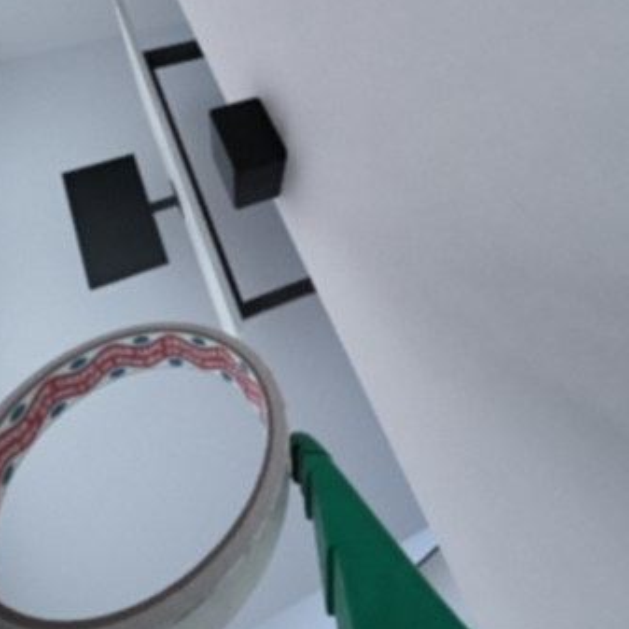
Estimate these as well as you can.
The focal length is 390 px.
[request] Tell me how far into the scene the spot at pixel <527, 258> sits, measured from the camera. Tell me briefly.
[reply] From the lens, the spot at pixel <527, 258> is about 8.9cm away.
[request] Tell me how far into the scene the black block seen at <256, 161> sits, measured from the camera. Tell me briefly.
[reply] From the lens, the black block seen at <256, 161> is about 17.5cm away.
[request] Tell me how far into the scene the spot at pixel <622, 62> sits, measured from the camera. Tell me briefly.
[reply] From the lens, the spot at pixel <622, 62> is about 5.6cm away.
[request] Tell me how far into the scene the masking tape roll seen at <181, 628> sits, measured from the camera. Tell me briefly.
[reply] From the lens, the masking tape roll seen at <181, 628> is about 9.0cm away.
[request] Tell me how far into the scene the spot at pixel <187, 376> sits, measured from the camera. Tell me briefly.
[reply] From the lens, the spot at pixel <187, 376> is about 195.6cm away.
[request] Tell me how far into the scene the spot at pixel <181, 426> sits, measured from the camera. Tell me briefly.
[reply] From the lens, the spot at pixel <181, 426> is about 192.9cm away.
